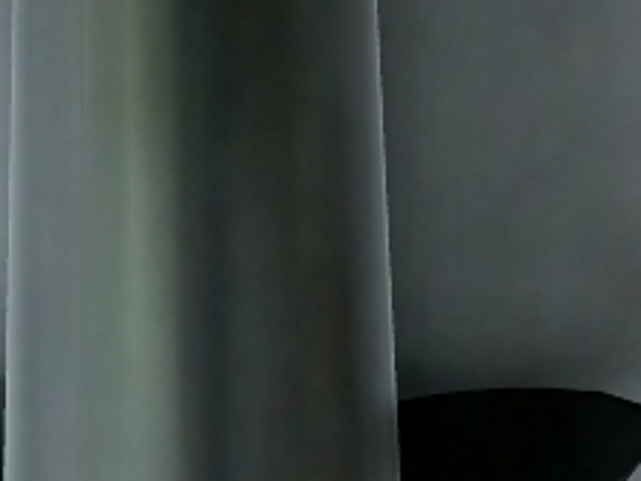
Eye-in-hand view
The point at (x=387, y=56) sits 6.2in from the camera.
Compared with the point at (x=169, y=102), the point at (x=494, y=152) is farther from the lens by 1.5in.
Of the point at (x=471, y=375) and the point at (x=285, y=85), the one with the larger depth is the point at (x=471, y=375).
